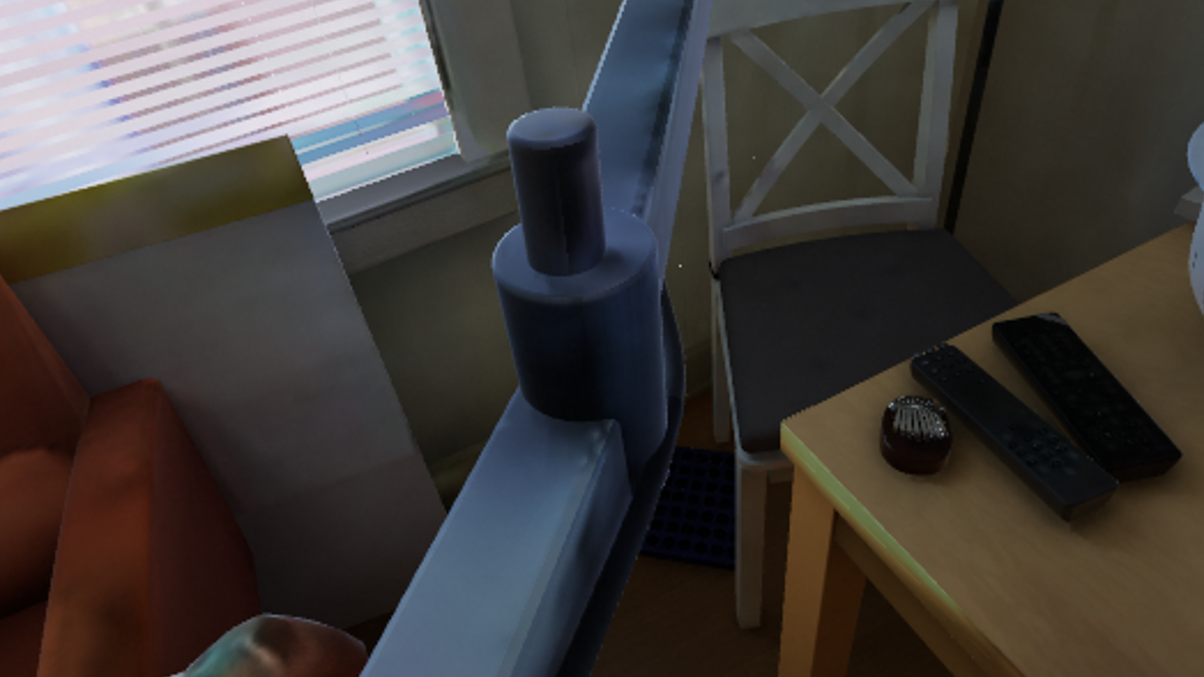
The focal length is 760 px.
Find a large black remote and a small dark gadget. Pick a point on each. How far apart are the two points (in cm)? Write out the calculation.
Large black remote: at (1046, 358), depth ≈ 61.3 cm
Small dark gadget: at (905, 417), depth ≈ 59.5 cm
Difference across the image ≈ 13.0 cm
Depth difference = 61.3 − 59.5 = 1.8 cm
Distance = √(difference across the image² + depth difference²) = √(13.0² + 1.8²) = 13.1 cm
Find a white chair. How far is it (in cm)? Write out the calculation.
Location: (825, 316)
Edge pixels: (711, 280), (987, 269)
Apparent size = √((987 − 711)² + (280 − 269)²) = 276 px
True size ≈ 39.9 cm
Distance = focal length × true size ÷ apparent size = 760 × 39.9 ÷ 276 = 109.9 cm
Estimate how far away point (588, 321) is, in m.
0.098
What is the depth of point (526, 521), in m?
0.099
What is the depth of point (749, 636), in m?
1.261
